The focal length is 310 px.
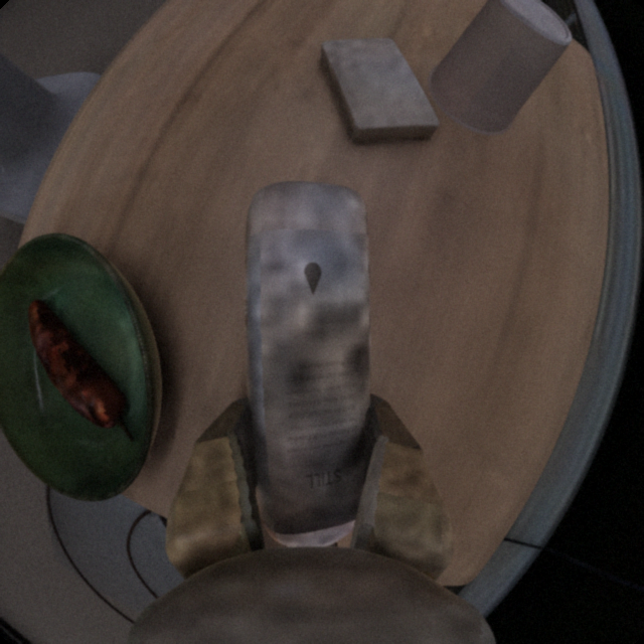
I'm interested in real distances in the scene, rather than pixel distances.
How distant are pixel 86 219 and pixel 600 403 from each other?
59.0 centimetres

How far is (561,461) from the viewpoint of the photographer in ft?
0.864

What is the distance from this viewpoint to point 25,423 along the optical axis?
0.583ft

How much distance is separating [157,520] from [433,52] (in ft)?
3.708

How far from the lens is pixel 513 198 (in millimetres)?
224

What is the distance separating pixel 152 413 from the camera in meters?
0.158

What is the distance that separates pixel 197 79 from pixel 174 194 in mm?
126

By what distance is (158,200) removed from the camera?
0.216 meters

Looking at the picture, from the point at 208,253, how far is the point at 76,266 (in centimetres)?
11.4

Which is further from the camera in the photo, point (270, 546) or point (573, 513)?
point (573, 513)

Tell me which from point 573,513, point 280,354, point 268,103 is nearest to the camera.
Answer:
point 280,354

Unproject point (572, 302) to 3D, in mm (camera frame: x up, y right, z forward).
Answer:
(19, 239, 228)

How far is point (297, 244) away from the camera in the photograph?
0.119 meters

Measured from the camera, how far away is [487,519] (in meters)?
0.232

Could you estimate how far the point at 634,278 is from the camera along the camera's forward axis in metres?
0.257

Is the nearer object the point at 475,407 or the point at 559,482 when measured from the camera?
the point at 475,407

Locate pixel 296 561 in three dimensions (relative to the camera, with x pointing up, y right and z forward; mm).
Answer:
(-58, -6, 59)
